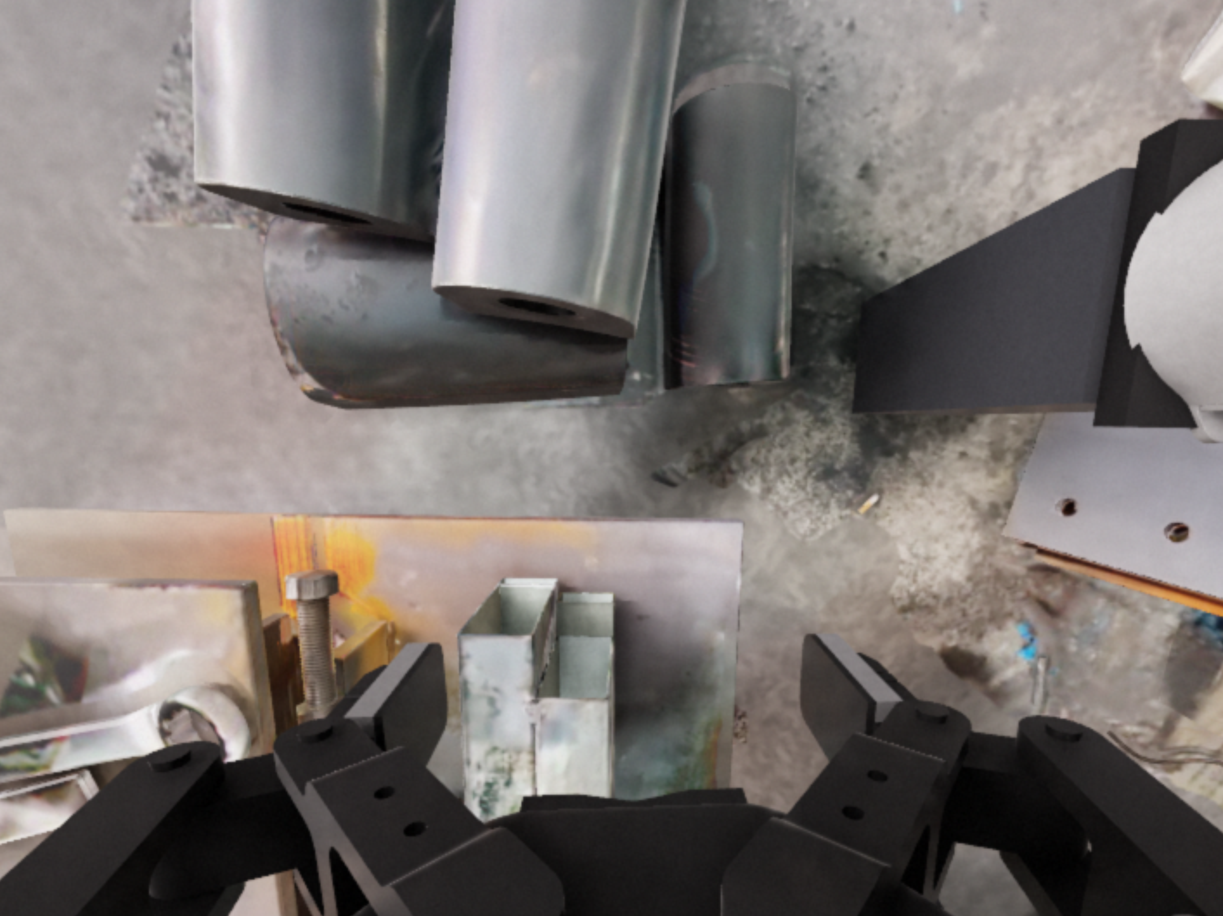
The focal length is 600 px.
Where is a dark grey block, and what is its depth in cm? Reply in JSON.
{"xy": [707, 298], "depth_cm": 65.9}
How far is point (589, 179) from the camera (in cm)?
36.8
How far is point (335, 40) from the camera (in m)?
0.35
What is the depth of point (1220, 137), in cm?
34.3
